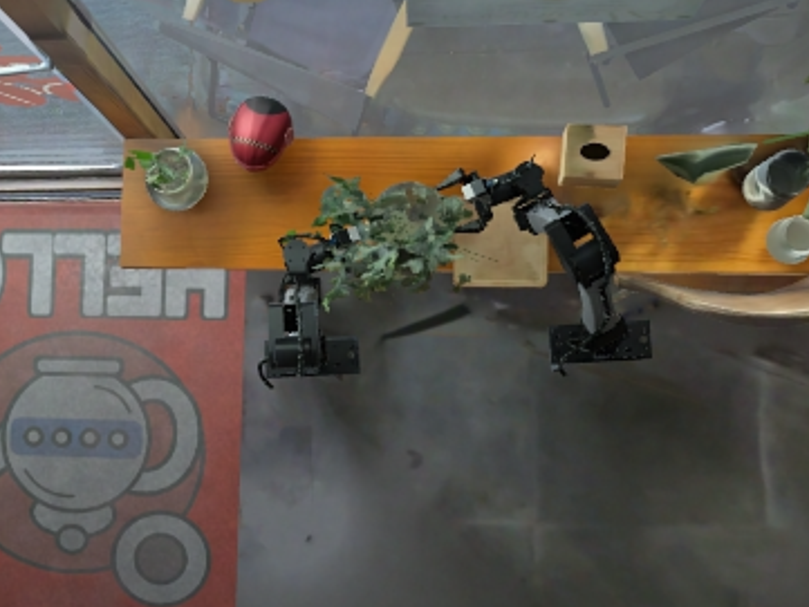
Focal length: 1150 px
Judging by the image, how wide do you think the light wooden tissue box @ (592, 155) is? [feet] That'd be about 0.4 feet.
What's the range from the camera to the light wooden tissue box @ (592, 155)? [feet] Roughly 8.2 feet from the viewpoint.
